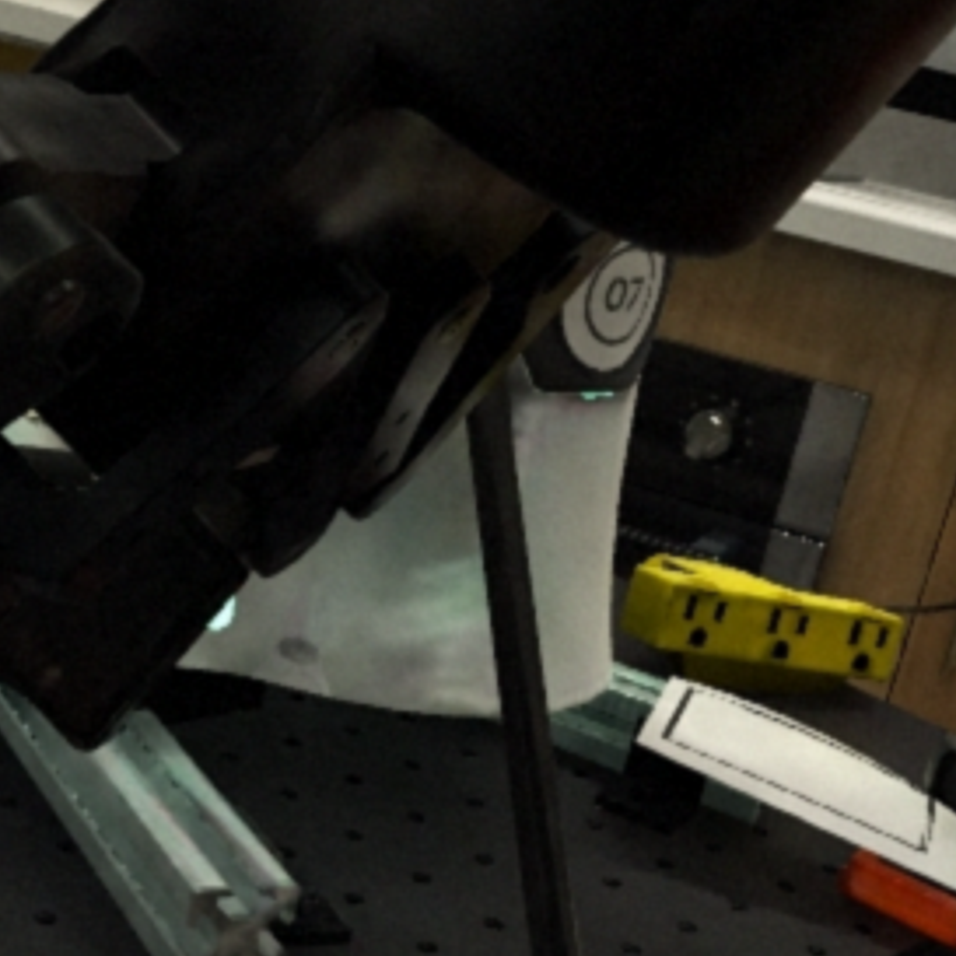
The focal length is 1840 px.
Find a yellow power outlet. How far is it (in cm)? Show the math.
Position in the image: (688, 621)
Opposite edges: (626, 604), (889, 669)
Size in pixels = √((889 - 626)² + (669 - 604)²) = 271 px
Physical size ≈ 11.1 cm
Distance = focal length × physical size / size in pixels = 1840 × 11.1 / 271 = 75.4 cm
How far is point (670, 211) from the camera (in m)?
0.156
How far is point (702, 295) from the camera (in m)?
1.528
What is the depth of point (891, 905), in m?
0.513
